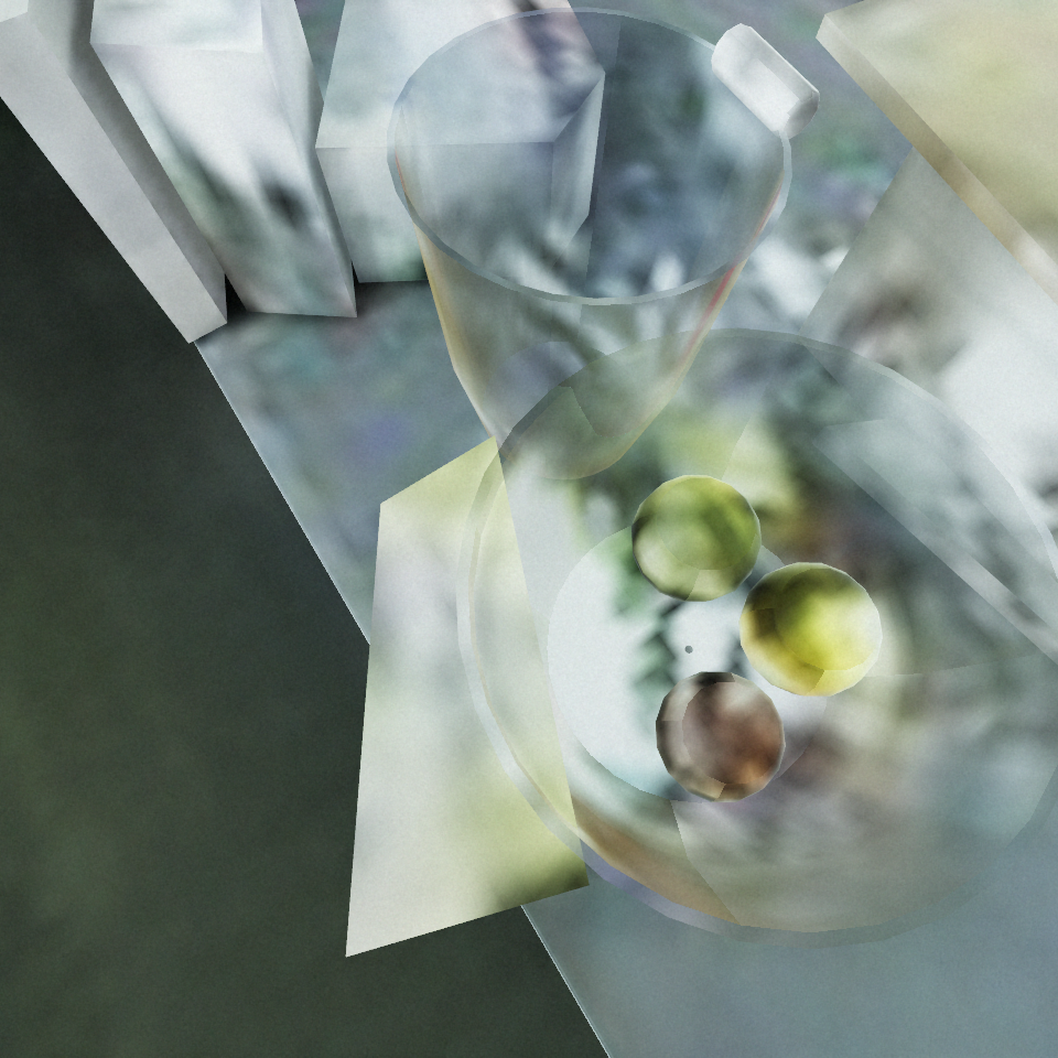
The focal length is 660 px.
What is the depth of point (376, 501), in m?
0.231
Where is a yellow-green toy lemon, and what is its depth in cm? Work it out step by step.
Location: (784, 613)
Edges: (762, 677), (857, 582)
Apparent size = sqrt((857 - 762)**2 + (677 - 582)**2) = 134 px
Actual size ~ 3.8 cm
Distance from the camera = focal length * actual size / apparent size = 660 * 3.8 / 134 = 18.7 cm
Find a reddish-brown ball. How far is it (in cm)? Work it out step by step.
Location: (745, 748)
Edges: (720, 671), (720, 802)
Apparent size = 802 - 671 = 131 px
Actual size ~ 3.4 cm
Distance from the camera = focal length * actual size / apparent size = 660 * 3.4 / 131 = 17.1 cm
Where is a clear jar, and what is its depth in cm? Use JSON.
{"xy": [582, 123], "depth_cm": 18.3}
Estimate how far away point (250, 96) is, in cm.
17.4
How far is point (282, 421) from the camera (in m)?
0.241
